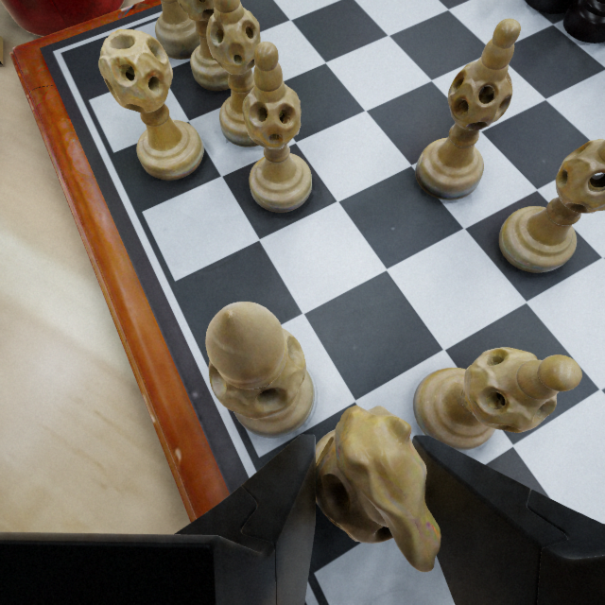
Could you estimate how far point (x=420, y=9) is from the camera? 223 mm.
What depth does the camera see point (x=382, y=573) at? 125 mm.
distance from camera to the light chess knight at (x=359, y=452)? 56 mm.
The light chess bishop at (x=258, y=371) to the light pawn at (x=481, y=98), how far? 133 mm.
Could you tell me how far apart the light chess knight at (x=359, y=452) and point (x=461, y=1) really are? 268 mm.
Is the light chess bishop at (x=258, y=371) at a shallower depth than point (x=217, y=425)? Yes.
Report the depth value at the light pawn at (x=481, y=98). 144 mm.
